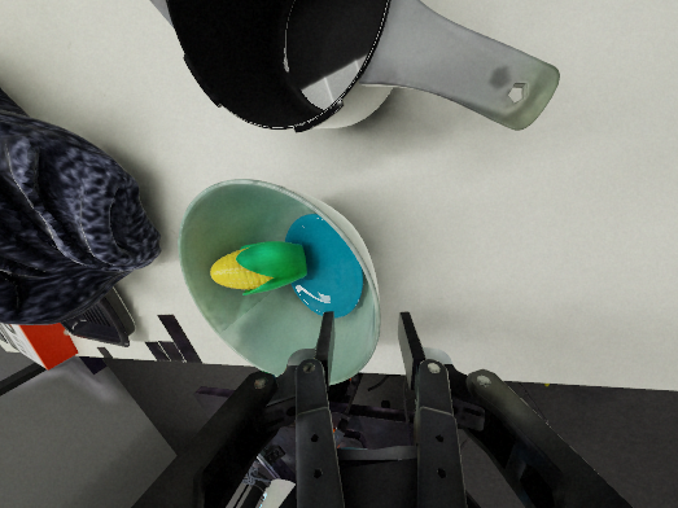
Operator: What's the hand-relative offset to the black saucepan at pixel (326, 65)? Roughly is fine.
Robot: left: 1 inch / up: 6 inches / forward: 4 inches
Operator: How far should you strafe to line up with the spot at pixel (450, 279)? Roughly is fine.
Robot: right: 3 inches
Operator: need to line the fingers up with the spot at pixel (460, 341), which way, left or right?
Robot: right
Operator: Tell me whether the hand should shift up or down, as the wrist camera sees it, to point at the spot at pixel (460, 341).
Robot: down
Operator: Still short of the spot at pixel (450, 279) after the jaws advance 6 inches straight ahead? (Y/N)
Robot: N
